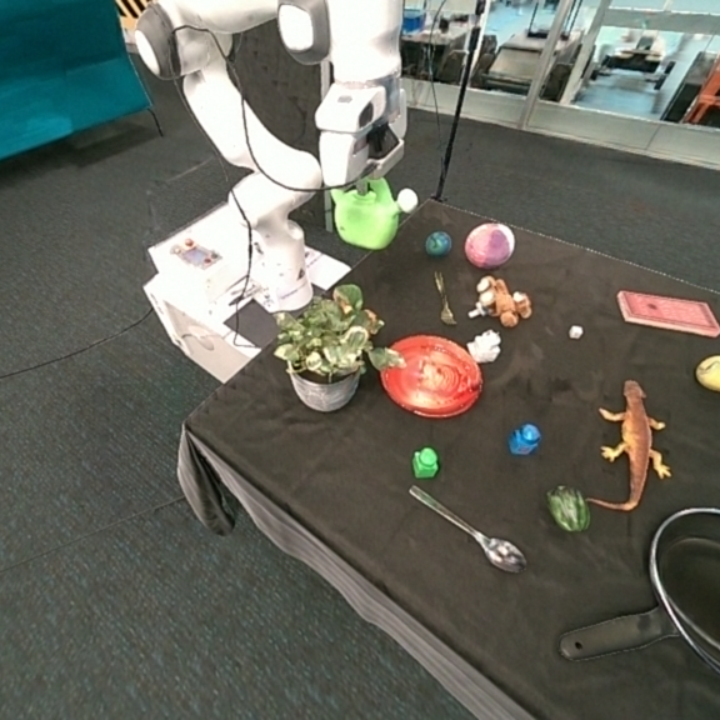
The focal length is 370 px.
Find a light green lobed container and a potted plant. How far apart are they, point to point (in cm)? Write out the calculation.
Light green lobed container: at (355, 218), depth ≈ 64.2 cm
Potted plant: at (325, 386), depth ≈ 61.7 cm
Gap across the image ≈ 29.5 cm
Depth gap = 64.2 - 61.7 = 2.5 cm
Total distance = √(gap across the image² + depth gap²) = √(29.5² + 2.5²) = 29.6 cm
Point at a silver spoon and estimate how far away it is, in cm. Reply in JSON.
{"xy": [505, 551], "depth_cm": 56.6}
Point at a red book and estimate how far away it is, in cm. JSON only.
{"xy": [628, 303], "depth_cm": 83.7}
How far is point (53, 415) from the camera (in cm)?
143.3
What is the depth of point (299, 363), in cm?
64.6
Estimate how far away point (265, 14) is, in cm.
60.8
